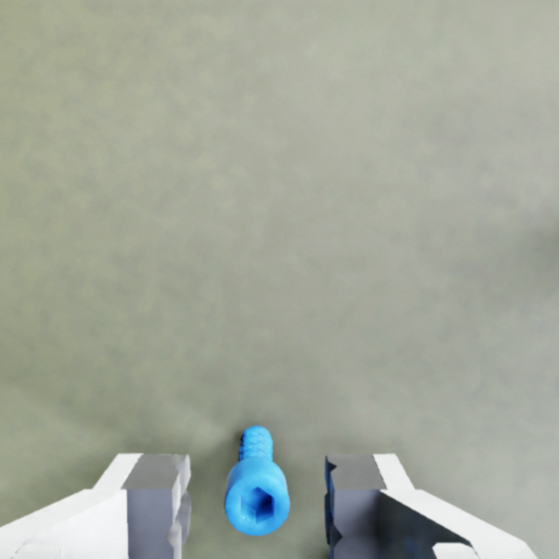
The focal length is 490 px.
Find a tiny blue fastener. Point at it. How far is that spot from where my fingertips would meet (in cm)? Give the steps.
Where the fingertips would meet: at (257, 483), depth ≈ 10.7 cm
Tiny blue fastener: at (252, 483), depth ≈ 9.3 cm
Ahead = object depth - fingertip depth = 9.3 - 10.7 = -1.4 cm
Right of the fingertips ≈ 0.0 cm
Down from the fingertips ≈ -0.6 cm
Straight-line distance = sqrt(ahead^2 + right^2 + down^2) = sqrt((-1.4)^2 + 0.0^2 + (-0.6)^2) = 1.5 cm
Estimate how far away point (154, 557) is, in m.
0.088
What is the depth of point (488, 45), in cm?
11.3
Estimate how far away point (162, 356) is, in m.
0.120
